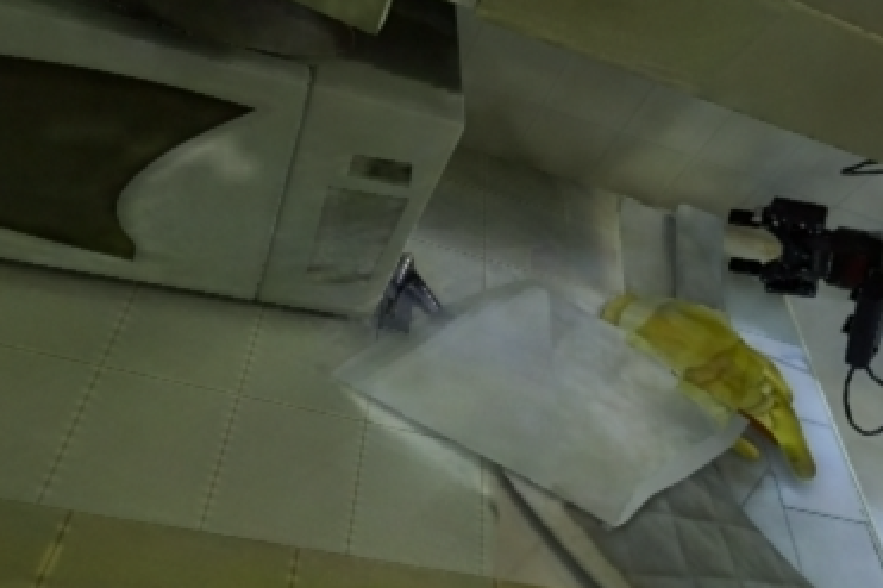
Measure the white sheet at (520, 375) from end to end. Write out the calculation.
Actual size ≈ 29.7 cm
Endpoints: (418, 319), (696, 471)
Apparent size = √((696 − 418)² + (471 − 319)²) = 317 px
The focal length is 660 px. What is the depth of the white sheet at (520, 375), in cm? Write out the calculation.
Distance = focal length × actual size / apparent size = 660 × 29.7 / 317 = 61.8 cm
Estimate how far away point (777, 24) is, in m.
0.375
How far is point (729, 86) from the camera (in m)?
0.407
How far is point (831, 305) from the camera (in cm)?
101.4
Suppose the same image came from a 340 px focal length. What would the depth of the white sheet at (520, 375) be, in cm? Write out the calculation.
Distance = focal length × actual size / apparent size = 340 × 29.7 / 317 = 31.9 cm
